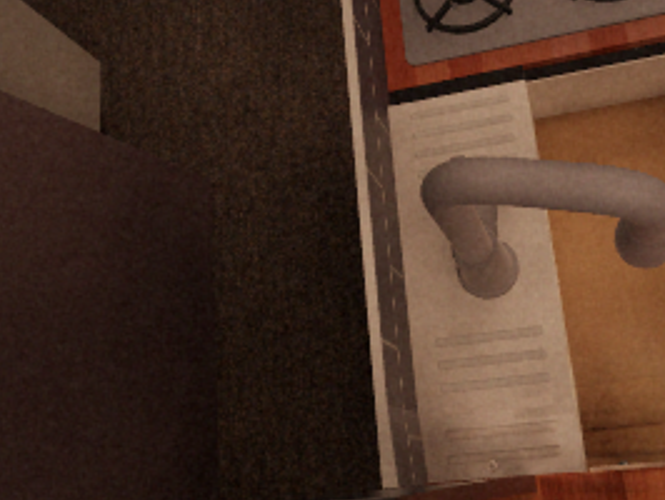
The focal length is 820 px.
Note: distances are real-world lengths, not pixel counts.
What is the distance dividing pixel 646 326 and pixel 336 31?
2.742 feet

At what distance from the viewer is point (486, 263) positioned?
583 mm

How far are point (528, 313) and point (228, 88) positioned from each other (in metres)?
0.899

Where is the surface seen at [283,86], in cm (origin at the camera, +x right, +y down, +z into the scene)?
(-8.1, -27.6, 137.3)

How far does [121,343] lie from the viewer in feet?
3.672

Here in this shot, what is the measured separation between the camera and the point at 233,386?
50.07 inches

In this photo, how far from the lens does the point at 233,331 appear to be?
129.4 cm

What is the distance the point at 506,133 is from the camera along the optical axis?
678 mm

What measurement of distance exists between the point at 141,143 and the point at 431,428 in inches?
37.46

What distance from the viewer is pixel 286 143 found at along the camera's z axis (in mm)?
1345

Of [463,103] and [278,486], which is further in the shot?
[278,486]

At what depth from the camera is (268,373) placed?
1.259 m

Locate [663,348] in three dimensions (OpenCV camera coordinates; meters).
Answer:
(0.285, 0.084, 0.697)

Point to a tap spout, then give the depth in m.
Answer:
(558, 178), 0.406 m

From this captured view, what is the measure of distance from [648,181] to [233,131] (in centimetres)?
104.5

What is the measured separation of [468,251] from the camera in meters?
0.550
